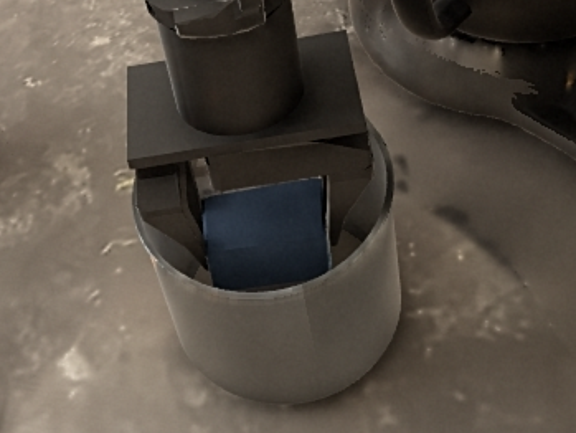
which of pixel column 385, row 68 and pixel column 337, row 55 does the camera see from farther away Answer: pixel column 385, row 68
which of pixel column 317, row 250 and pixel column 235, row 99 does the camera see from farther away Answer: pixel column 317, row 250
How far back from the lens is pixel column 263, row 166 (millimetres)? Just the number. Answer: 552
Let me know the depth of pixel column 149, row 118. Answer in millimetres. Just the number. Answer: 558
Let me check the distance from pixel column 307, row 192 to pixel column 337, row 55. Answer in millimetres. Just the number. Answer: 80
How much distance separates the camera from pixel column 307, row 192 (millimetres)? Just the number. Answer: 622
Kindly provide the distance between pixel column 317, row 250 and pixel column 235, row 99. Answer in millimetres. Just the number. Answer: 110
